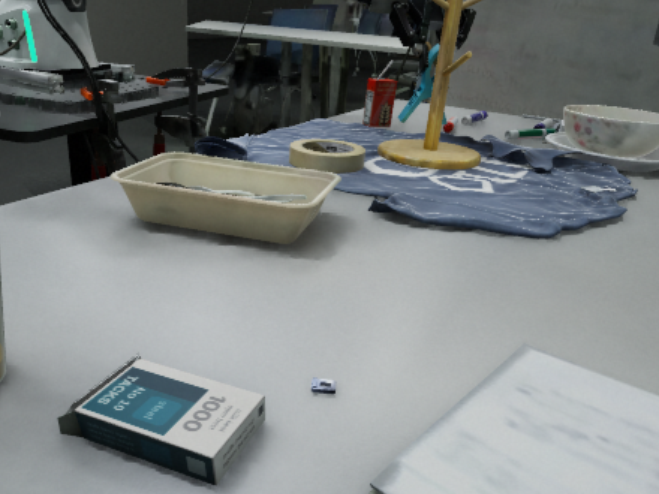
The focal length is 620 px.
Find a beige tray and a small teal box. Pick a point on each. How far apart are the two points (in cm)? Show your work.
Beige tray: pixel (155, 202), depth ≈ 63.6 cm
Small teal box: pixel (131, 424), depth ≈ 32.4 cm
Gap across the image ≈ 19.0 cm
Depth gap = 63.6 - 32.4 = 31.2 cm
Straight-line distance = √(gap across the image² + depth gap²) = √(19.0² + 31.2²) = 36.5 cm
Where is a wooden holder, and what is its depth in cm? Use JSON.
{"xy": [460, 159], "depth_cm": 94.7}
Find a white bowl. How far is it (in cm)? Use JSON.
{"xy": [635, 141], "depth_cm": 100.5}
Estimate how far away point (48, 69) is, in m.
1.007
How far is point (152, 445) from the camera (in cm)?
32.0
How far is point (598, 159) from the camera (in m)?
1.017
